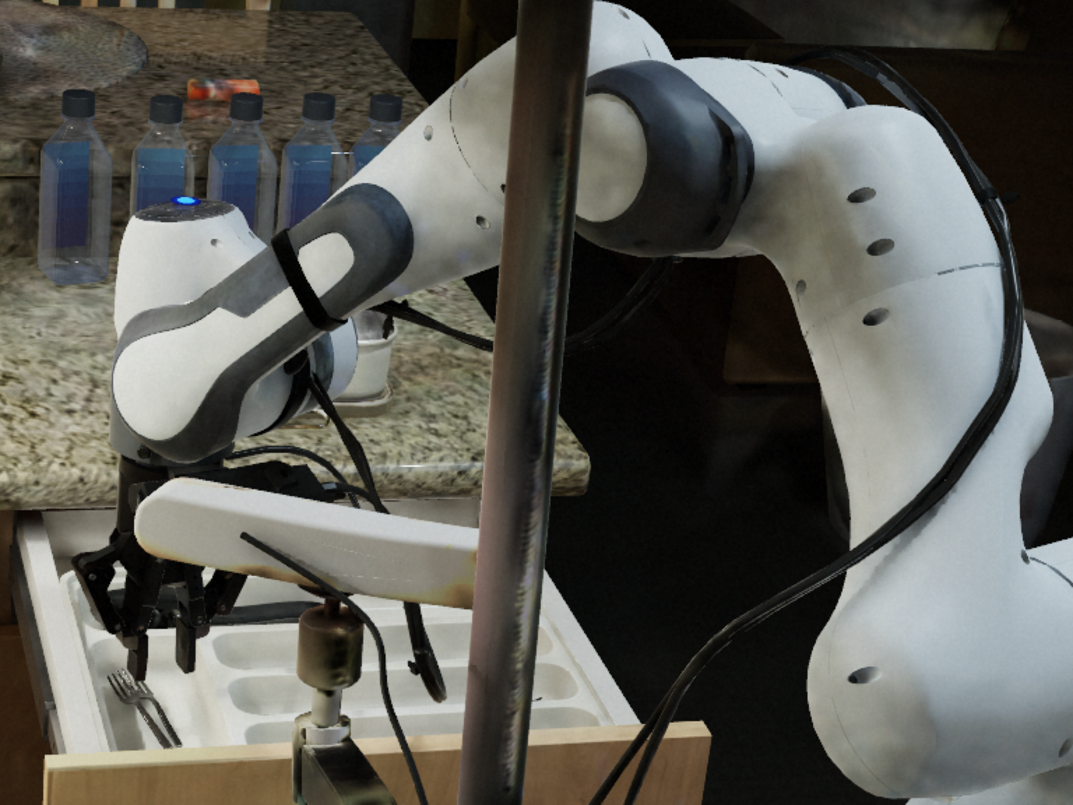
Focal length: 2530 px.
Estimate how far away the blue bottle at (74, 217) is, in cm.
237.9
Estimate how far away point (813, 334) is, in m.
1.31
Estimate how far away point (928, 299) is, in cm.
127.3
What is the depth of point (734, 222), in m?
1.32
